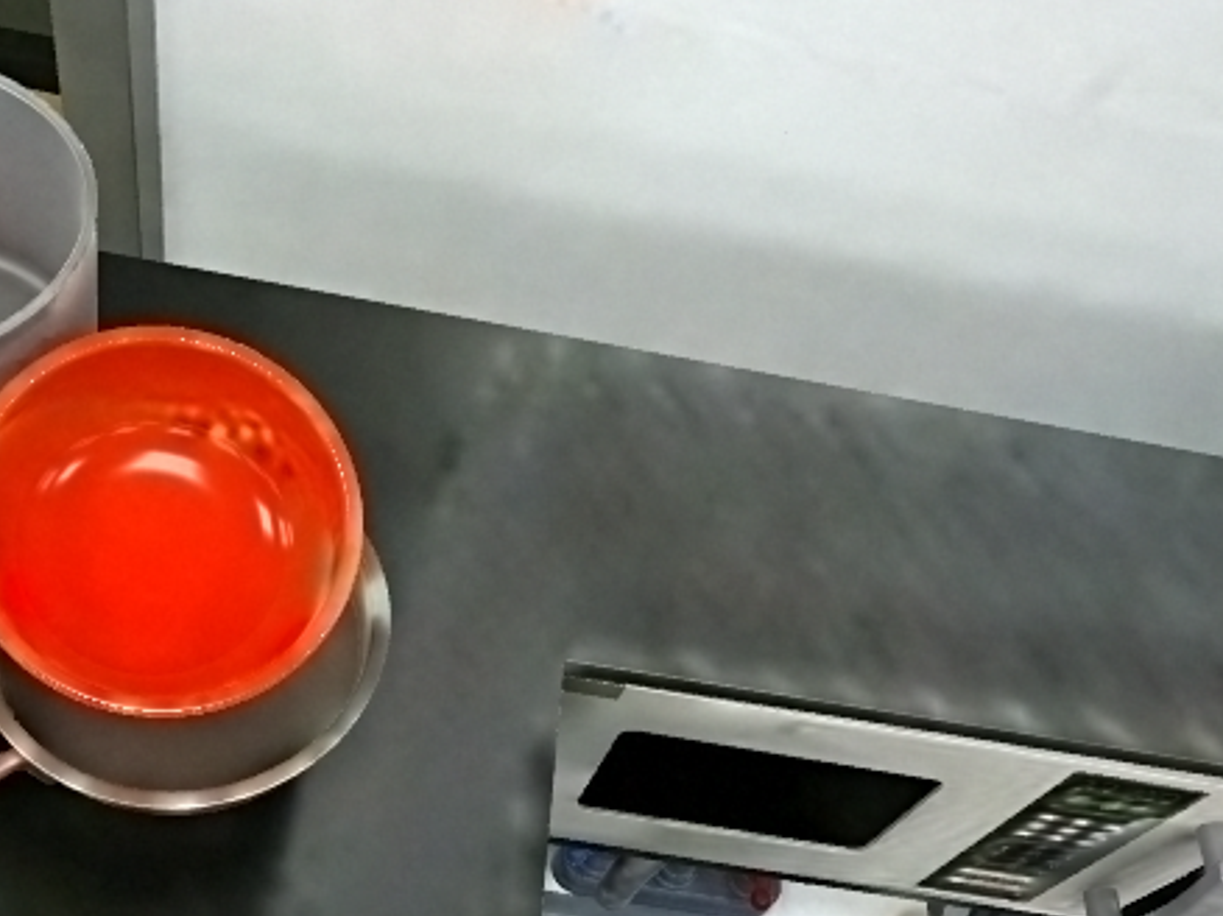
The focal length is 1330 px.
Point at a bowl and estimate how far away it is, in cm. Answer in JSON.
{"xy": [157, 490], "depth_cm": 42.3}
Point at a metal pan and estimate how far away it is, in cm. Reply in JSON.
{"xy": [277, 741], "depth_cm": 40.2}
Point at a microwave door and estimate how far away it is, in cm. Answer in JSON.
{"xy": [897, 811], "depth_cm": 51.7}
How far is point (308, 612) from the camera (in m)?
0.40
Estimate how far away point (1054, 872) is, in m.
0.55
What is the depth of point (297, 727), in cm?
40.5
